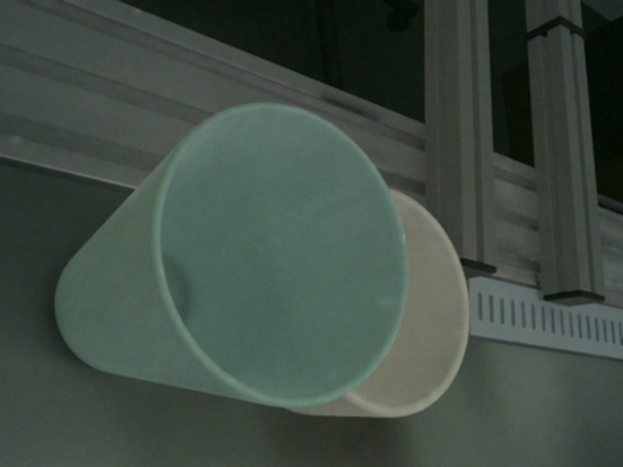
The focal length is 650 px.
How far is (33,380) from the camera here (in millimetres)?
251

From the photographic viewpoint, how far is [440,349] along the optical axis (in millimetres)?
308

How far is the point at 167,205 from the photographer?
0.245 metres

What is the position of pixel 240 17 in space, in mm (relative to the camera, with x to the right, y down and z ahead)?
(-144, -443, 1335)

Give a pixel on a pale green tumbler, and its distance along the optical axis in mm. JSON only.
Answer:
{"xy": [270, 222], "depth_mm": 238}

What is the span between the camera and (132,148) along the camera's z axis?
295 millimetres

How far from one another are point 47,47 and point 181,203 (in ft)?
0.332

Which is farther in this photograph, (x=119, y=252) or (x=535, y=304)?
(x=535, y=304)

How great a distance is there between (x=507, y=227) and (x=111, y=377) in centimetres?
28.8

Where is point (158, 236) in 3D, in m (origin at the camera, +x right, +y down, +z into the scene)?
(-0.036, 0.001, 0.153)

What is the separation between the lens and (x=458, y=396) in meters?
0.386

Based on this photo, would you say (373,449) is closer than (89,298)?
No

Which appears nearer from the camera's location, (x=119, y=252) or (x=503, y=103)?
(x=119, y=252)

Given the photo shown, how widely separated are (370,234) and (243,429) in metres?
0.137

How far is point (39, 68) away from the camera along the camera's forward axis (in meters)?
0.286

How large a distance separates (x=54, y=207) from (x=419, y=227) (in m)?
0.163

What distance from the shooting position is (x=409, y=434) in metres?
0.358

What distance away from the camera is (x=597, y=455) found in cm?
45.5
